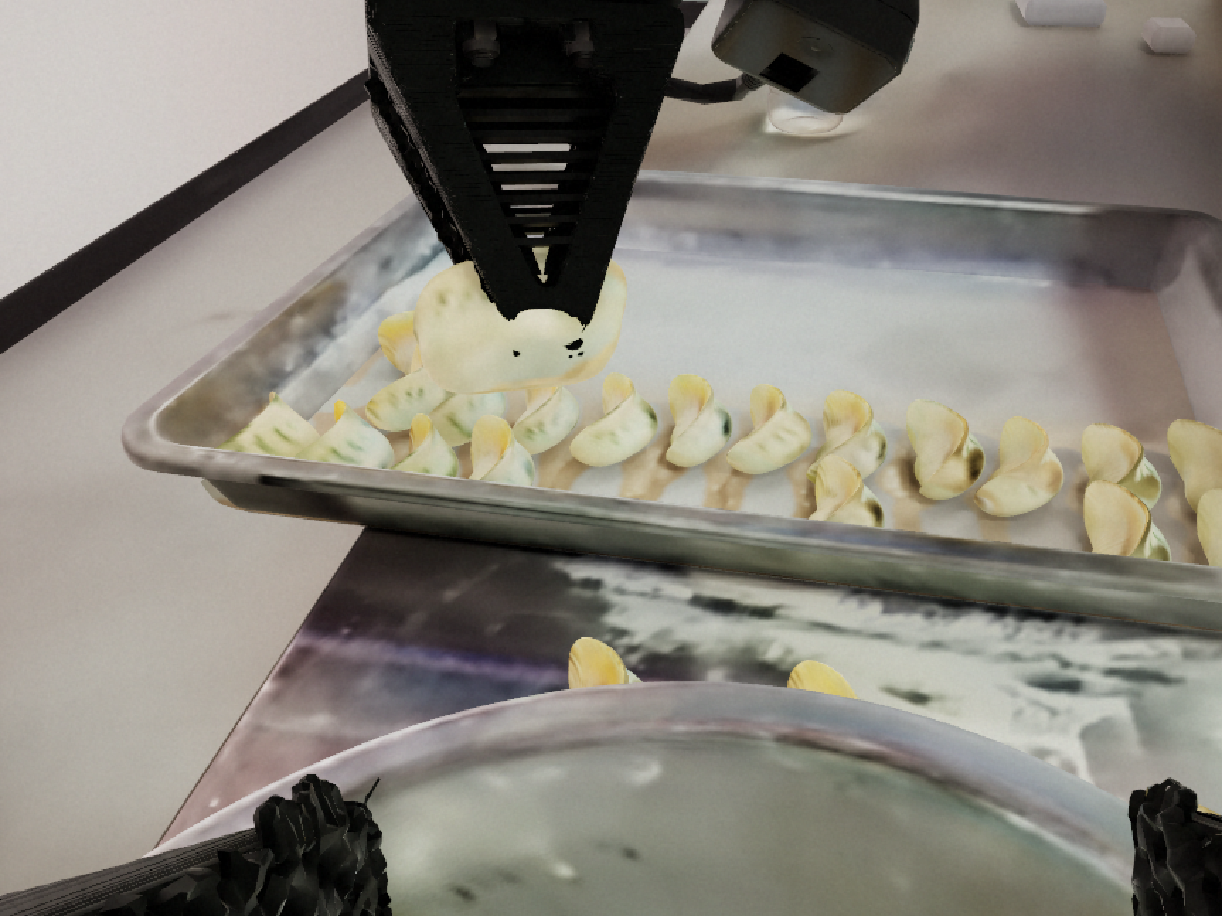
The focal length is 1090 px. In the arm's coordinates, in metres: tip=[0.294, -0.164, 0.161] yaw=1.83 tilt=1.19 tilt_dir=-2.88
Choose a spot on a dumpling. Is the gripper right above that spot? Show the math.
Dumpling: pixel (466, 358)
Going straight down, the gripper lands: below the picture
Gap right in the picture ≈ -0.062 m
Gap up in the picture ≈ 0.158 m
Picture right, in the arm's axes = (cos(yaw), sin(yaw)) = (cos(1.83), sin(1.83)) = (-0.256, 0.967)
Picture up, in the arm's axes = (-sin(yaw), cos(yaw)) = (-0.967, -0.256)
Move = gap right × picture right + gap up × picture up = -0.062 × (-0.256, 0.967) + 0.158 × (-0.967, -0.256) = (-0.137, -0.100) m
Target = tip + move = (0.294, -0.164) + (-0.137, -0.100) = (0.157, -0.264) m
Length of the move = √((-0.137)² + (-0.100)²) = 0.170 m
Lined up (within 0.02 m)? 0.170 ≥ 0.02, so no
